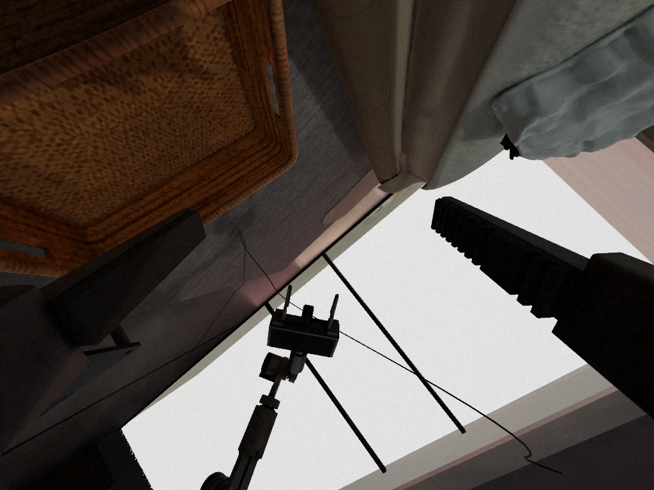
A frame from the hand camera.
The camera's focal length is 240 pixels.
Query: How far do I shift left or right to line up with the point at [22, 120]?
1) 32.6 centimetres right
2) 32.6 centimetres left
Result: 2
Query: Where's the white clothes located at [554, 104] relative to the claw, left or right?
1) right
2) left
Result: 1
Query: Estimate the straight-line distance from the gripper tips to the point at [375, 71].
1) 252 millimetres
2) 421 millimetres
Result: 2
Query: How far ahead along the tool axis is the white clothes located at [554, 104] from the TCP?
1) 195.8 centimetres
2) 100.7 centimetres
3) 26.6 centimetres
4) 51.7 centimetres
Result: 3
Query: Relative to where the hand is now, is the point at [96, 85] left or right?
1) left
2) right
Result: 1
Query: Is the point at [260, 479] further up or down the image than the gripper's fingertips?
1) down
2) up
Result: 1
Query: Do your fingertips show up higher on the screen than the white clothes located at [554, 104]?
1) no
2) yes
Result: 1
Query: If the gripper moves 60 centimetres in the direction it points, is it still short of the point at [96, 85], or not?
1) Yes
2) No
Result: 2
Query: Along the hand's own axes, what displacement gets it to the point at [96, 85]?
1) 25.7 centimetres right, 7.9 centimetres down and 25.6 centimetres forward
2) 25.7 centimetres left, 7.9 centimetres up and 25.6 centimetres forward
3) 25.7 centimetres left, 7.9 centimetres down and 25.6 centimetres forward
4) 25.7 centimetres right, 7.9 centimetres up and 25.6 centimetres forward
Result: 2
